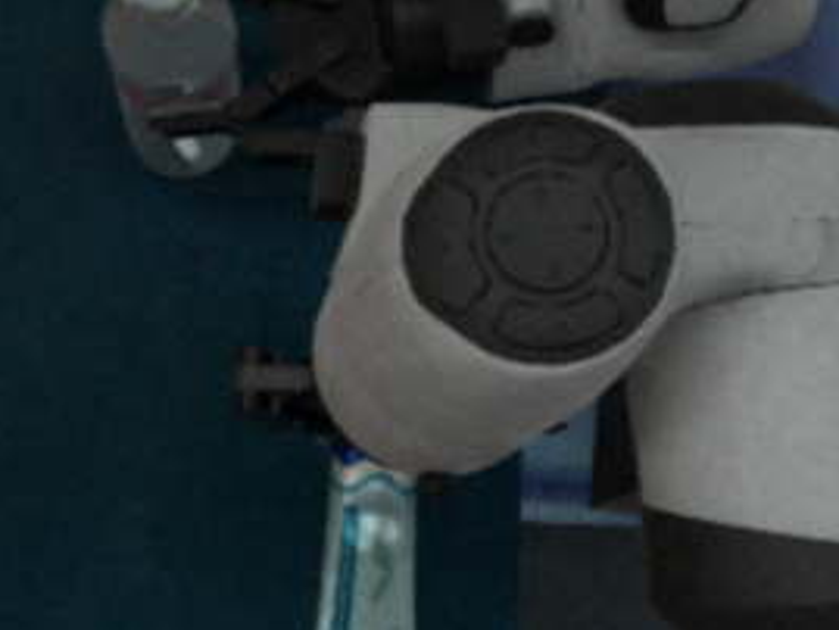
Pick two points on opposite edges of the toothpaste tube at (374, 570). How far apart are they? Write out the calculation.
Actual size ≈ 4.0 cm
Endpoints: (322, 570), (414, 570)
Apparent size = 414 - 322 = 92 px
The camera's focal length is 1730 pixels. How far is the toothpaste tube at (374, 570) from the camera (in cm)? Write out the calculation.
Distance = focal length · actual size / apparent size = 1730 · 4.0 / 92 = 75.2 cm
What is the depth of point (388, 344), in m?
0.477
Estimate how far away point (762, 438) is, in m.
0.492
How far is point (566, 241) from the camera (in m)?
0.450
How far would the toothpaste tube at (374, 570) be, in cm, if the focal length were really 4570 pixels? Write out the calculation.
Distance = focal length · actual size / apparent size = 4570 · 4.0 / 92 = 198.7 cm
